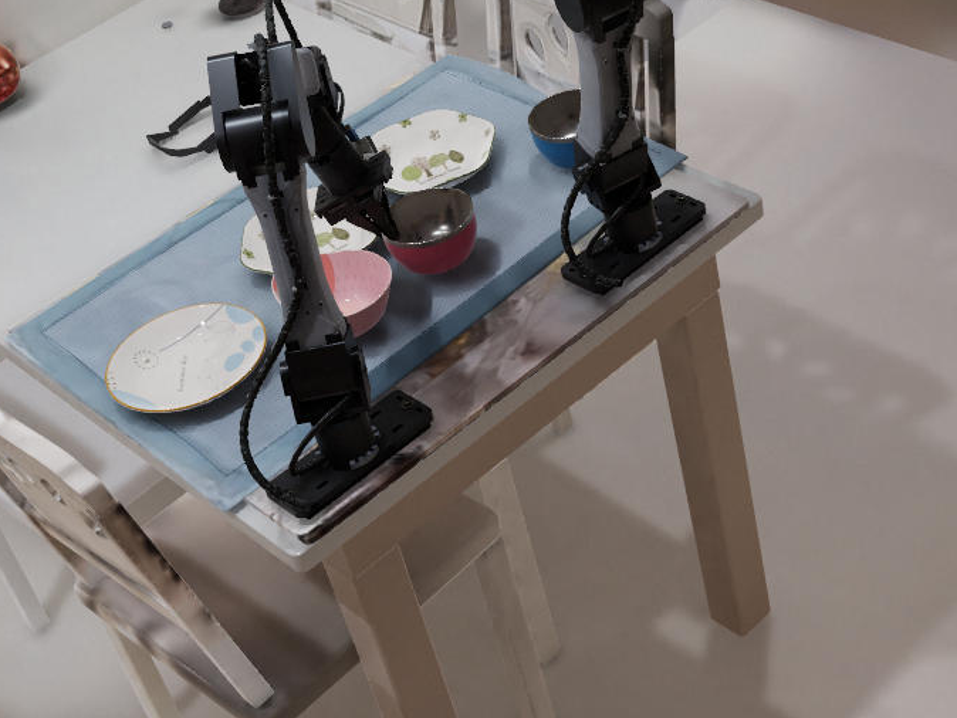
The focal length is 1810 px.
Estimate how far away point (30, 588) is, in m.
2.934
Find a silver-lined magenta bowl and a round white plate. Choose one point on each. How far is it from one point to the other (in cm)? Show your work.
Silver-lined magenta bowl: at (426, 217), depth ≈ 229.6 cm
Round white plate: at (200, 344), depth ≈ 224.3 cm
Offset in the image plane ≈ 31.7 cm
Depth offset = 229.6 - 224.3 = 5.3 cm
Straight-line distance = sqrt(offset in the image plane^2 + depth offset^2) = sqrt(31.7^2 + 5.3^2) = 32.1 cm
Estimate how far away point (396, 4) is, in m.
2.912
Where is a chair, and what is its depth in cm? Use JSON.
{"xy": [276, 654], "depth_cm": 221.8}
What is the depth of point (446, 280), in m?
2.263
